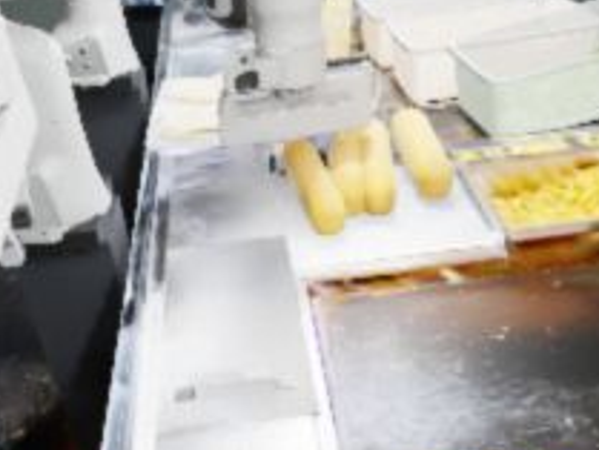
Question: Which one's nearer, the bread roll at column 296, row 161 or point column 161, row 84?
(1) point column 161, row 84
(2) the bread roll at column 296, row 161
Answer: (2) the bread roll at column 296, row 161

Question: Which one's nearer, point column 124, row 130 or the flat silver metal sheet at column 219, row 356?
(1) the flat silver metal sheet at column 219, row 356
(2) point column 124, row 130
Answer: (1) the flat silver metal sheet at column 219, row 356

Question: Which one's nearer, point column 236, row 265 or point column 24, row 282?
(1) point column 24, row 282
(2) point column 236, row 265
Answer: (2) point column 236, row 265

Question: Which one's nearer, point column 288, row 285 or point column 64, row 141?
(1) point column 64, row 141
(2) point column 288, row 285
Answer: (2) point column 288, row 285

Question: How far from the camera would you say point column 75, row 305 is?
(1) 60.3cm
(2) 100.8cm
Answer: (2) 100.8cm

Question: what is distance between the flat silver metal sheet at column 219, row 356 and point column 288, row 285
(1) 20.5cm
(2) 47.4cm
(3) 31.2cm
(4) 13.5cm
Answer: (4) 13.5cm

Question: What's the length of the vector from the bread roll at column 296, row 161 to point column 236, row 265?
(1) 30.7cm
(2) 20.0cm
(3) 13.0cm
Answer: (2) 20.0cm

